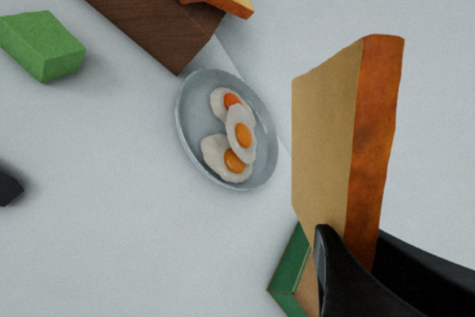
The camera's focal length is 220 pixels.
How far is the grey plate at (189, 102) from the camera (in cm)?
30.0
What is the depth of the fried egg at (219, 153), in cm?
30.9
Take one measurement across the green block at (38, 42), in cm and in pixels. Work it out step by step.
Real span ≈ 4.7 cm
Edges: (18, 63), (59, 22)
Apparent span = √((59 - 18)² + (63 - 22)²) = 58 px
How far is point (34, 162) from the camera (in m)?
0.167
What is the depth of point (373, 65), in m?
0.071
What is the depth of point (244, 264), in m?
0.286
